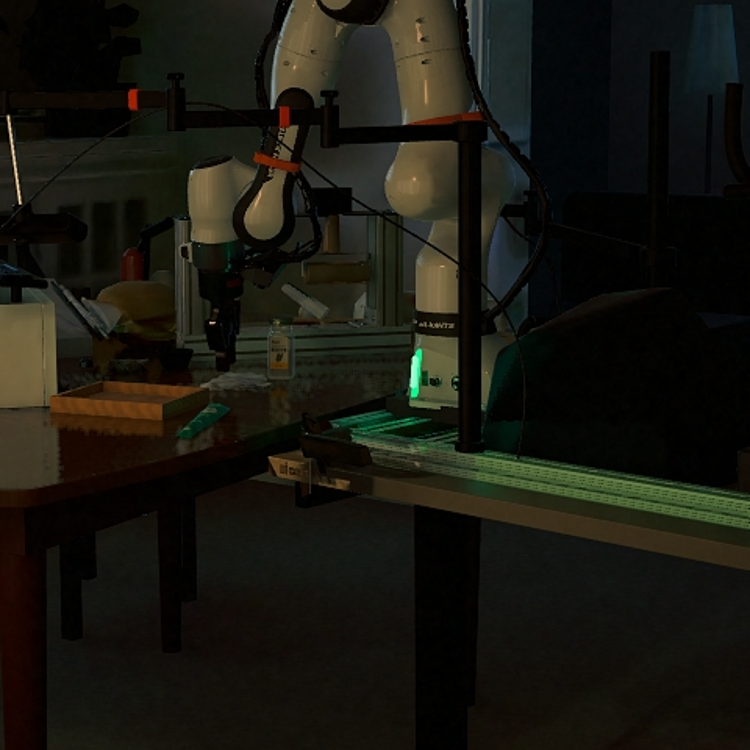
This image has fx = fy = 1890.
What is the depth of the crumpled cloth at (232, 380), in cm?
333.3
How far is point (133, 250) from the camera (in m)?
4.207
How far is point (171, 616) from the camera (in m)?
4.256
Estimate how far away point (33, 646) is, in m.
2.595
